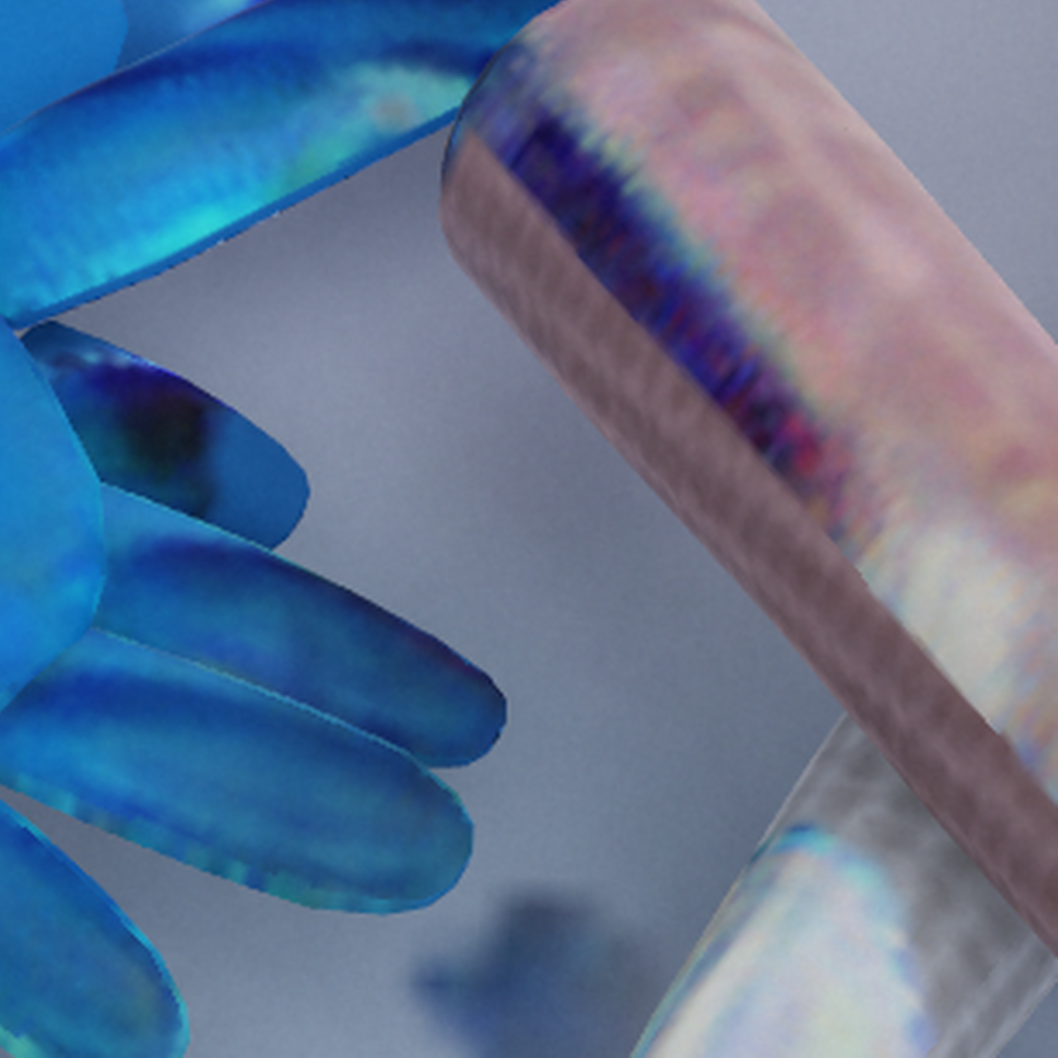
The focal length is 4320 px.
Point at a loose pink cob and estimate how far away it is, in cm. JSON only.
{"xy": [711, 356], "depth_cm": 48.2}
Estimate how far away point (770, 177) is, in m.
0.489
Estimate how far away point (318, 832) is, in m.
0.492
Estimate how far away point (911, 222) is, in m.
0.487
